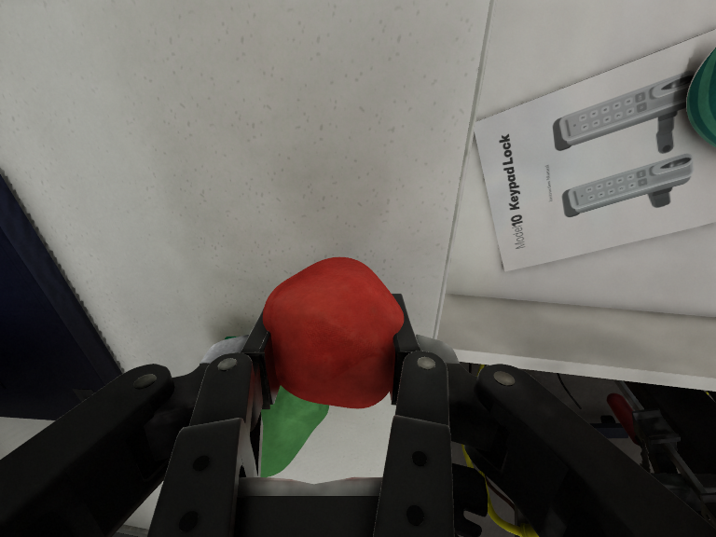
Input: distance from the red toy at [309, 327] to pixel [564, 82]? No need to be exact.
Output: 0.29 meters
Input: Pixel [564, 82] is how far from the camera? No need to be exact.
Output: 0.25 meters
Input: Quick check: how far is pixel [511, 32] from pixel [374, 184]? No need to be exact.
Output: 0.20 meters
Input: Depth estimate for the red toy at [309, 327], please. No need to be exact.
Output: 0.09 meters
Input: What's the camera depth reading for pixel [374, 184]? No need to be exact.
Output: 0.15 meters
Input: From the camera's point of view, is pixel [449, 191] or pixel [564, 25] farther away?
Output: pixel [564, 25]
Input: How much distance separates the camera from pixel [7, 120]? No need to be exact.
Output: 0.16 meters
